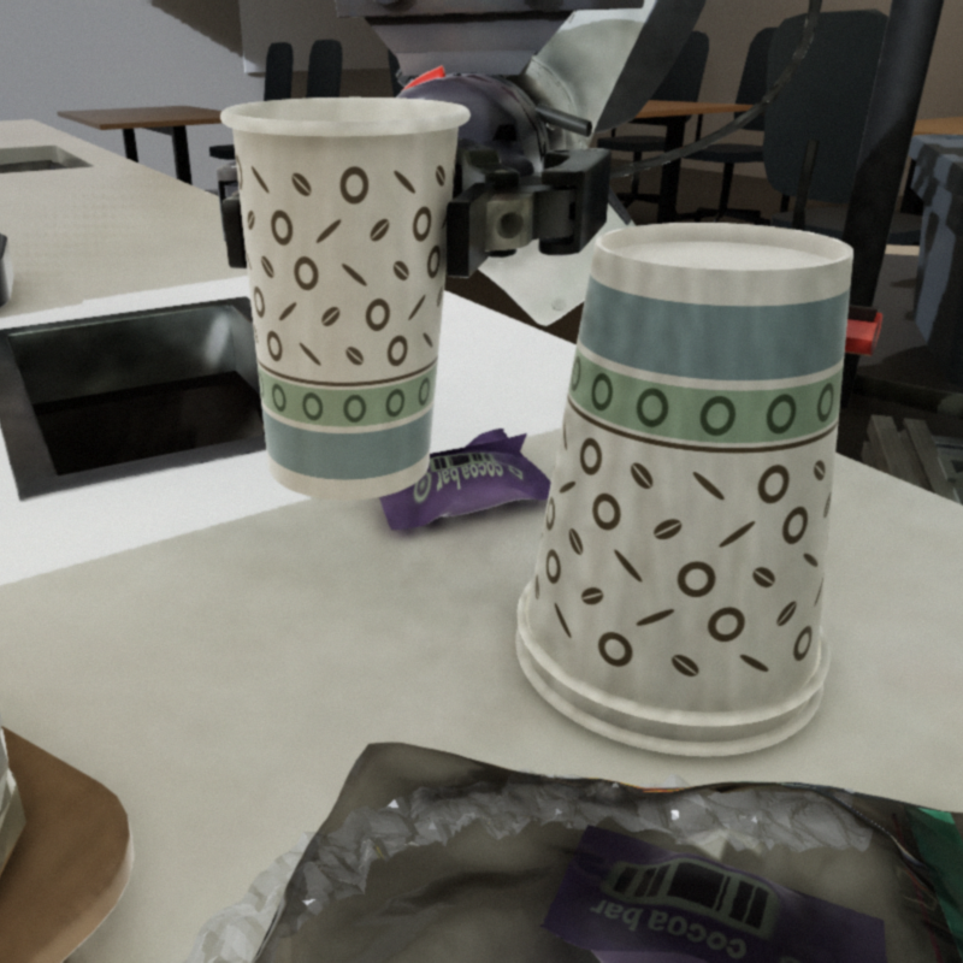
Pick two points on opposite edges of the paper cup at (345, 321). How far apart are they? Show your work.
Actual span ≈ 13.1 cm
Endpoints: (345, 97), (345, 500)
Span in pixels = 500 - 97 = 403 px
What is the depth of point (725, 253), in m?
0.231
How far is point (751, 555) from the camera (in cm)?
21.5
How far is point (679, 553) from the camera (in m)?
0.216
